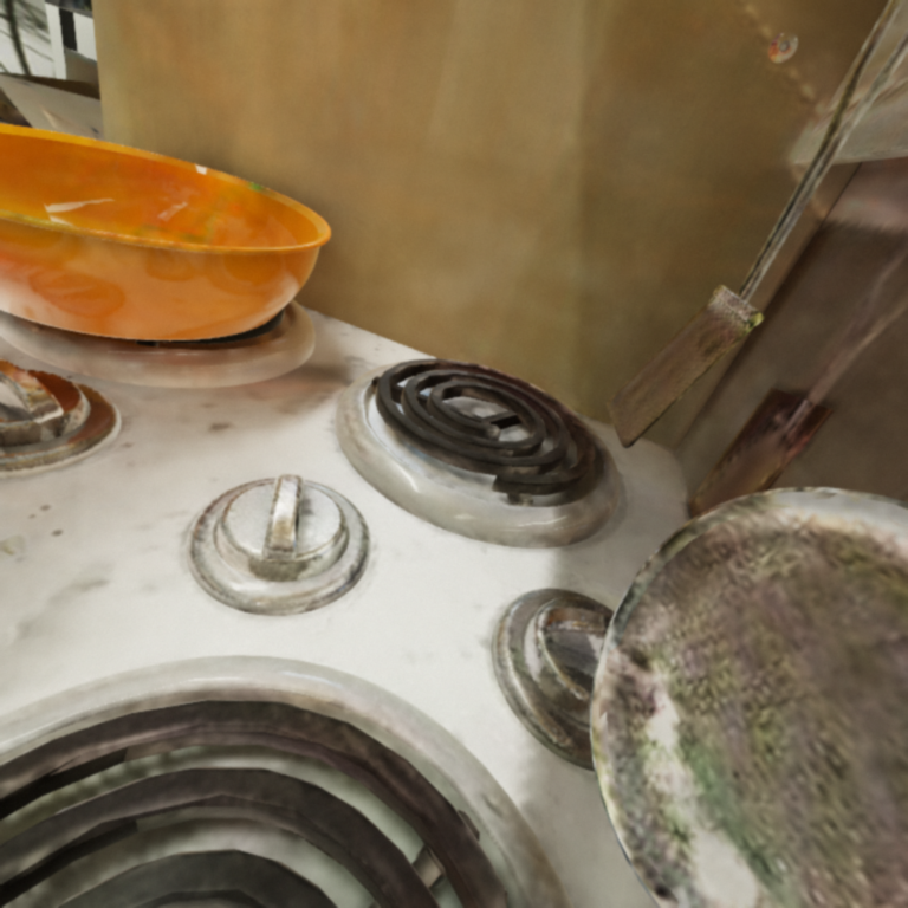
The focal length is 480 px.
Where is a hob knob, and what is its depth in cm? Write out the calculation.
Pixel: (252, 538)
Opposite edges: (222, 558), (339, 506)
Apparent size = √((339 - 222)² + (558 - 506)²) = 128 px
True size ≈ 3.5 cm
Depth = focal length · true size / apparent size = 480 · 3.5 / 128 = 13.1 cm
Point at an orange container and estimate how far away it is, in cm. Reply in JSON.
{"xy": [227, 258], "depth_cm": 16.6}
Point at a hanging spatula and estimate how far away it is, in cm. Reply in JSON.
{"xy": [732, 320], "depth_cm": 11.2}
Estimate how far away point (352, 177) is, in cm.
26.3
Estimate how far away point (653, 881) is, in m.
0.052
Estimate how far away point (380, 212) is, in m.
0.267
